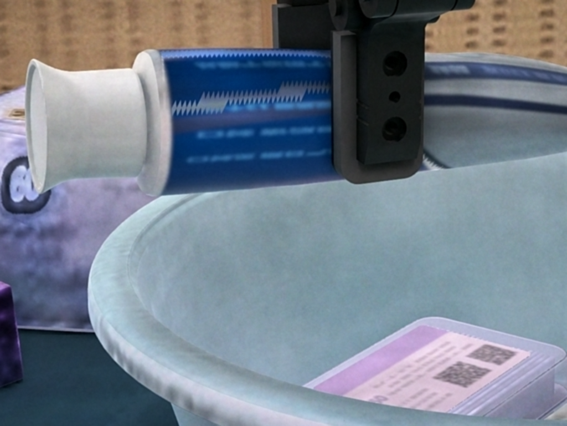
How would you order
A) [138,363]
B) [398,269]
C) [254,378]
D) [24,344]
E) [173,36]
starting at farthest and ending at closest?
[173,36]
[24,344]
[398,269]
[138,363]
[254,378]

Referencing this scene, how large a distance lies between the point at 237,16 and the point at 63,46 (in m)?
0.169

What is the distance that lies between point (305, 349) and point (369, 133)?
0.187 metres

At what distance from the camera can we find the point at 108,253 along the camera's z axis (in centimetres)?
40.3

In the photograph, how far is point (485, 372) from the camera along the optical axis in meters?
0.438

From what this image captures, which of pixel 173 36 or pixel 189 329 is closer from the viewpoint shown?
pixel 189 329

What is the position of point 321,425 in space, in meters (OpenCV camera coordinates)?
(0.008, 0.047, 0.297)

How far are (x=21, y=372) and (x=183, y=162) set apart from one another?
22.6cm

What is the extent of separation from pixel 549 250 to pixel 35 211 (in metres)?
0.210

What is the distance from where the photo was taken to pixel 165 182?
1.075ft

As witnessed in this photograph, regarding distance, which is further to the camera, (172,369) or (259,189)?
(259,189)

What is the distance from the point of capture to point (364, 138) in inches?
12.76

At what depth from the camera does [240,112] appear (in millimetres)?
326

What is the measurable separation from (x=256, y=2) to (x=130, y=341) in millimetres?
900

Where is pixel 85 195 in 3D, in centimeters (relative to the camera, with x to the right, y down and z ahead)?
(-8.1, -0.7, 55.2)

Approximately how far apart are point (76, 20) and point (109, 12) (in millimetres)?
33

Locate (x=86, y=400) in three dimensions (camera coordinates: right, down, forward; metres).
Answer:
(-0.074, 0.070, 0.506)

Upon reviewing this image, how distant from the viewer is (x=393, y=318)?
511mm

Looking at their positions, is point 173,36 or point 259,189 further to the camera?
point 173,36

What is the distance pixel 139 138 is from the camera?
0.323 metres

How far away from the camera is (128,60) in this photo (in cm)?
125.2

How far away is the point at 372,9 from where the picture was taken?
0.973ft

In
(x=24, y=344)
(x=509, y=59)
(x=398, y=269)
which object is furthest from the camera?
(x=24, y=344)
